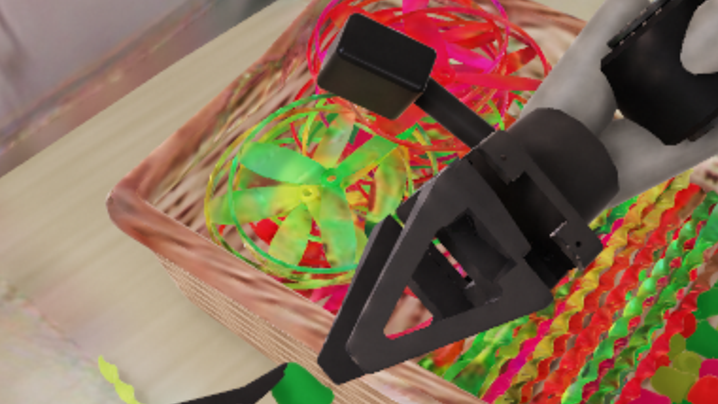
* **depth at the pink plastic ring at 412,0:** 0.725 metres
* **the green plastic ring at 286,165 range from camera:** 0.648 metres
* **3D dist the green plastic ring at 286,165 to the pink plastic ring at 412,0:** 0.159 metres
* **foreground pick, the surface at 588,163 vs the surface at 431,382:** The surface at 588,163
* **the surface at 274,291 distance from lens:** 0.583 metres
